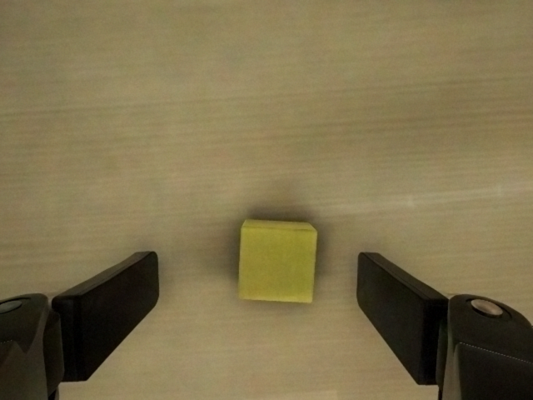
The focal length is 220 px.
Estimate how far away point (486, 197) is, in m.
0.10
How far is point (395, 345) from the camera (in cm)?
6.2
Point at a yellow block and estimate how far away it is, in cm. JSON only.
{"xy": [264, 274], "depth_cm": 8.9}
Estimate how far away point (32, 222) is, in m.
0.11
